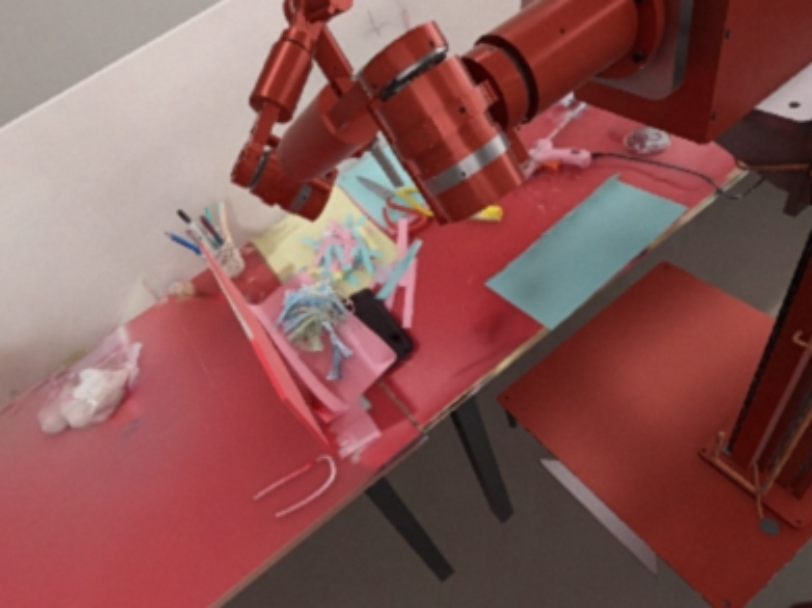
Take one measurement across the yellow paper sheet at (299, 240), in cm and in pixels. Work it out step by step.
Physical size ≈ 21.3 cm
Opposite edges: (266, 263), (355, 204)
Apparent size = √((355 - 266)² + (263 - 204)²) = 107 px
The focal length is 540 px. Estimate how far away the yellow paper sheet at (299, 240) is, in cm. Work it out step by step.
Distance from the camera = focal length · physical size / apparent size = 540 · 21.3 / 107 = 107.5 cm
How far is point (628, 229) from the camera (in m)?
0.851
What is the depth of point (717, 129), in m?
0.529
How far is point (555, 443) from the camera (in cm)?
115.6
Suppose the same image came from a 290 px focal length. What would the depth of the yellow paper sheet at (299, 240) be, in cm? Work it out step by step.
Distance from the camera = focal length · physical size / apparent size = 290 · 21.3 / 107 = 57.7 cm
